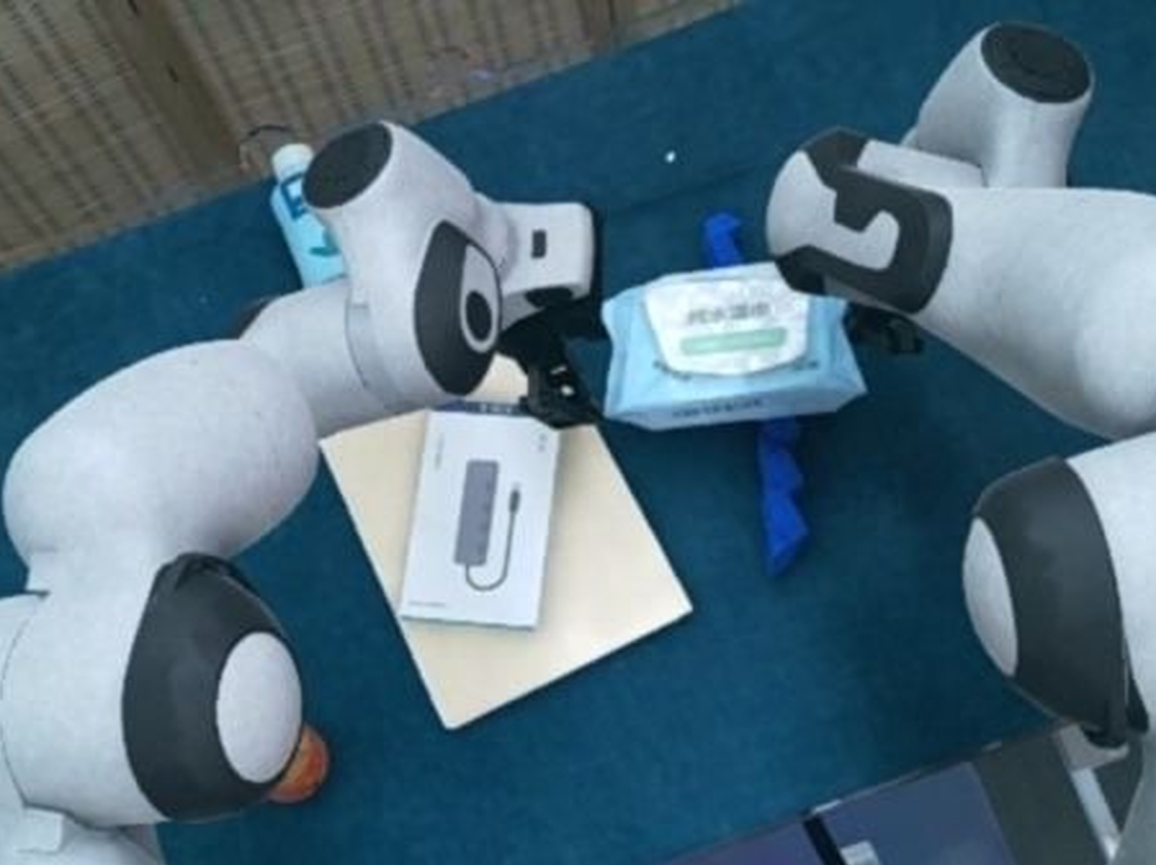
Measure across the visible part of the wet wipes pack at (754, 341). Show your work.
Actual span ≈ 17.7 cm
Opposite edges: (612, 357), (844, 332)
Apparent span = √((844 − 612)² + (357 − 332)²) = 233 px
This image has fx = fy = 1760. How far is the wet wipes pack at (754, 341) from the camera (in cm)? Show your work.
Depth = focal length × actual span / apparent span = 1760 × 17.7 / 233 = 133.7 cm
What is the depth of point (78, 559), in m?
0.815
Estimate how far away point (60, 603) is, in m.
0.803
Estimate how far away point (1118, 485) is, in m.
0.696
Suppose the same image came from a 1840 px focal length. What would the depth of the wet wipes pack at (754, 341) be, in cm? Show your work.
Depth = focal length × actual span / apparent span = 1840 × 17.7 / 233 = 139.8 cm
